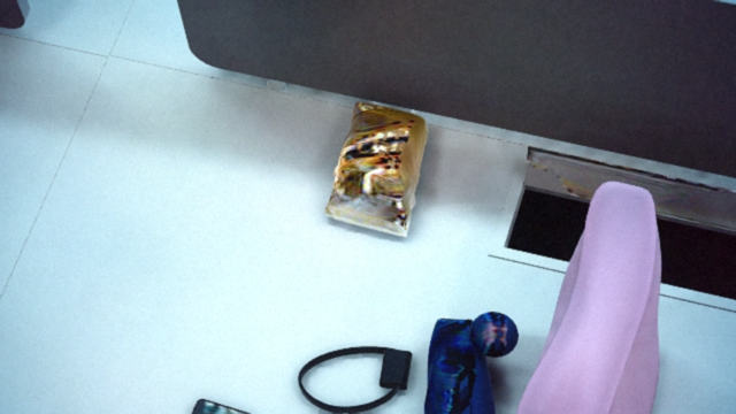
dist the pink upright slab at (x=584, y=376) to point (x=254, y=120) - 0.65 m
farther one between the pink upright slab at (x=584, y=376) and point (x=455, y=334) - point (x=455, y=334)
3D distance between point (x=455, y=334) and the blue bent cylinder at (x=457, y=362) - 0.04 m
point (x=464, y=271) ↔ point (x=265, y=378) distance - 0.25 m
